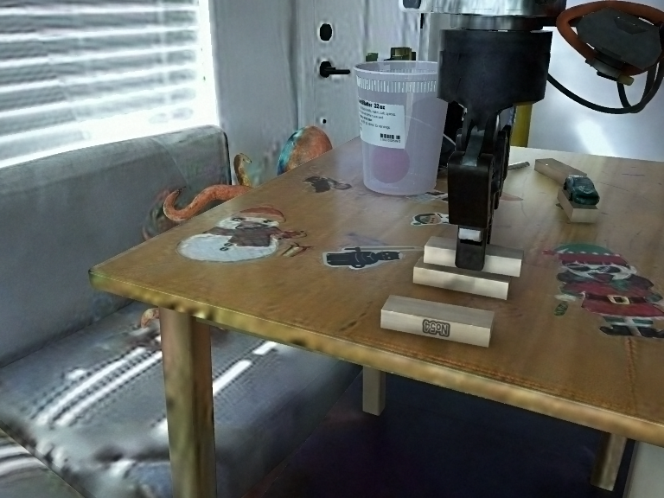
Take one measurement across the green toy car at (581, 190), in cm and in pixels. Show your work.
Real span ≈ 3.0 cm
Edge pixels: (567, 190), (596, 190)
Span in the image = 596 - 567 = 29 px
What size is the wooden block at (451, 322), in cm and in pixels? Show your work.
Real span ≈ 7.6 cm
Edge pixels: (381, 311), (492, 329)
Span in the image = √((492 - 381)² + (329 - 311)²) = 112 px
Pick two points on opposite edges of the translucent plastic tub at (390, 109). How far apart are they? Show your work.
Real span ≈ 9.5 cm
Edge pixels: (360, 131), (445, 123)
Span in the image = √((445 - 360)² + (131 - 123)²) = 85 px
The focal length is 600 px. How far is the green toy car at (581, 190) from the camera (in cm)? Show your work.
Depth = focal length · real span / span in the image = 600 · 3.0 / 29 = 62.1 cm
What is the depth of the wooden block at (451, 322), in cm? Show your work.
Depth = focal length · real span / span in the image = 600 · 7.6 / 112 = 40.7 cm
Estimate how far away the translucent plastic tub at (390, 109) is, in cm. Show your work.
Depth = focal length · real span / span in the image = 600 · 9.5 / 85 = 67.1 cm
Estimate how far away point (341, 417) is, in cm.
115.6
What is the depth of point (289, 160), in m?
1.552
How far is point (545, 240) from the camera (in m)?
0.574
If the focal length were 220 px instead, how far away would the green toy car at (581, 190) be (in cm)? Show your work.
Depth = focal length · real span / span in the image = 220 · 3.0 / 29 = 22.8 cm
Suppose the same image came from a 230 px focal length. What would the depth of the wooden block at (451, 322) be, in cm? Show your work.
Depth = focal length · real span / span in the image = 230 · 7.6 / 112 = 15.6 cm
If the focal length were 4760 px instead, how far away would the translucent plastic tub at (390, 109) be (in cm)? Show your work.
Depth = focal length · real span / span in the image = 4760 · 9.5 / 85 = 532.0 cm
